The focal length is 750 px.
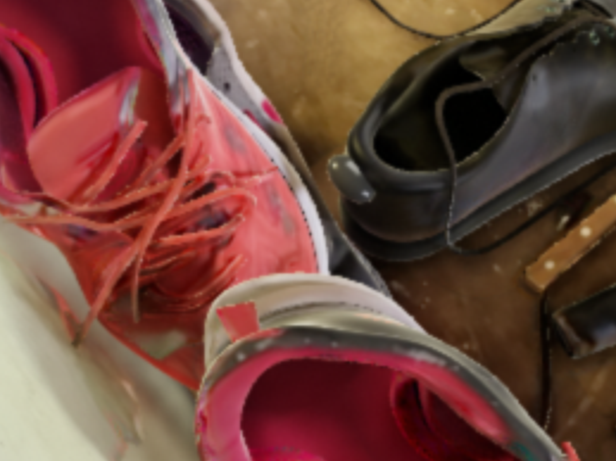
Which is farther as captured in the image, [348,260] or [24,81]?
[348,260]

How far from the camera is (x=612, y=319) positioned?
426 millimetres

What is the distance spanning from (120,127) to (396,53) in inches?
10.92

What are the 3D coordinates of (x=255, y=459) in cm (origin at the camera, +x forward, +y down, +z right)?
(29.8, 9.2, -2.1)

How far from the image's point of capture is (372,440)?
0.30 meters

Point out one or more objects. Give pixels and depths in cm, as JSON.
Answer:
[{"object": "red shoe", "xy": [60, 24], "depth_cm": 35.1}]

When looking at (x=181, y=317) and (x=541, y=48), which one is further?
(x=541, y=48)

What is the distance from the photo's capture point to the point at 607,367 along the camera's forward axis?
1.474 feet

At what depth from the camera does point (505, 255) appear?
0.48m

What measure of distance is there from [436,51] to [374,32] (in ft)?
0.46

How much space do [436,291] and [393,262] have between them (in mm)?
33

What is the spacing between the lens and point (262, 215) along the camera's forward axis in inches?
14.98

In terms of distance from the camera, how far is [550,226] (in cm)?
48.4

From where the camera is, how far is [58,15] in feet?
1.15

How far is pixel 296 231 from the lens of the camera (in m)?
0.39

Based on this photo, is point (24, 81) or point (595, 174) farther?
point (595, 174)

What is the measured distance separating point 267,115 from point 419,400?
197mm

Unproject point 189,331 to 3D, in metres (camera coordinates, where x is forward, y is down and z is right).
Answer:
(0.364, 0.049, -0.058)
